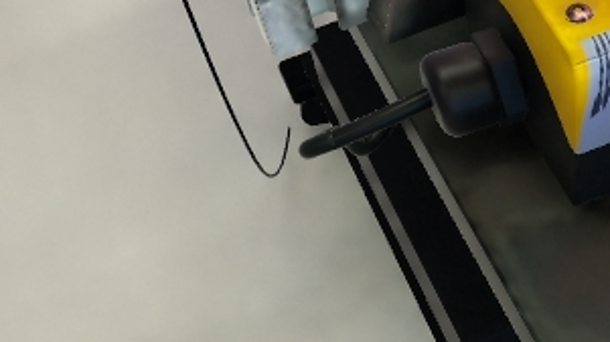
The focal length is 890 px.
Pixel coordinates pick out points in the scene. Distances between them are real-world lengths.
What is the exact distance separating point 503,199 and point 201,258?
960 millimetres

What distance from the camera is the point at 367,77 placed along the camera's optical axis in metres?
1.04

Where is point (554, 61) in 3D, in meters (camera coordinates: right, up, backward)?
(0.058, 0.026, -0.205)

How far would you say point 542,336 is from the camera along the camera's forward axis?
0.21 metres

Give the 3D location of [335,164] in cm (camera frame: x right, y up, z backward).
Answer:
(4.3, 0.8, -122.0)

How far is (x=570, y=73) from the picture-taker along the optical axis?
196 mm

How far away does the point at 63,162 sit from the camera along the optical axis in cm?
133.3

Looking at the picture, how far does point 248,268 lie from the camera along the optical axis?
114.9 cm

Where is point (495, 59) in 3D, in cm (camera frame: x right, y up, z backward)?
(5.0, 2.9, -23.0)

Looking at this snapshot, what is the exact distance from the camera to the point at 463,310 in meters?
0.82

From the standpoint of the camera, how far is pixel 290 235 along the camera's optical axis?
1165 millimetres

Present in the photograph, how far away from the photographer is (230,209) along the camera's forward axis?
1.21 metres

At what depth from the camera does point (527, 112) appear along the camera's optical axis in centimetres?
24.4
